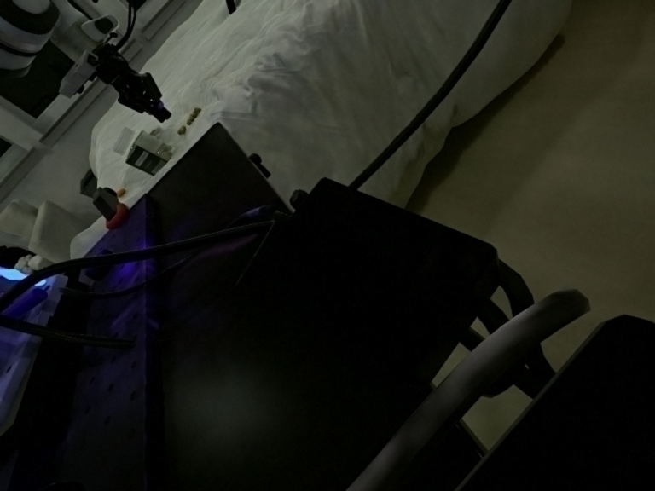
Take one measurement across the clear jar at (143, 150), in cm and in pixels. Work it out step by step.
Actual size ≈ 8.7 cm
Endpoints: (134, 167), (151, 135)
Size in pixels = √((151 − 134)² + (167 − 135)²) = 36 px
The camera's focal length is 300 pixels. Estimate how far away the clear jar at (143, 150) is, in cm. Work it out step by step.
Depth = focal length × actual size ÷ size in pixels = 300 × 8.7 ÷ 36 = 72.5 cm
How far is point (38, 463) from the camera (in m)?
0.199
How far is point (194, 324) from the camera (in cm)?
21.8
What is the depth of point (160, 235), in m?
0.340
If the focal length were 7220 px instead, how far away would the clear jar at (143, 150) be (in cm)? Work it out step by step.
Depth = focal length × actual size ÷ size in pixels = 7220 × 8.7 ÷ 36 = 1744.8 cm
